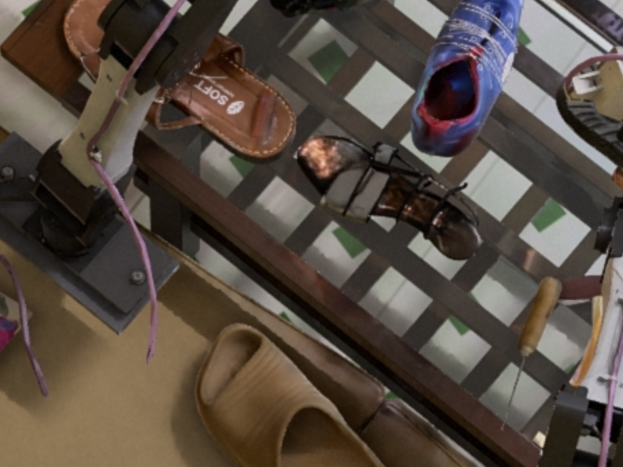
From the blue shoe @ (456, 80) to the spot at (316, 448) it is 1.4 feet.
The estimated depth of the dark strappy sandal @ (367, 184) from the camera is 14.6 feet.
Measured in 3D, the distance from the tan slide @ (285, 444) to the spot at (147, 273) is 0.9 feet.
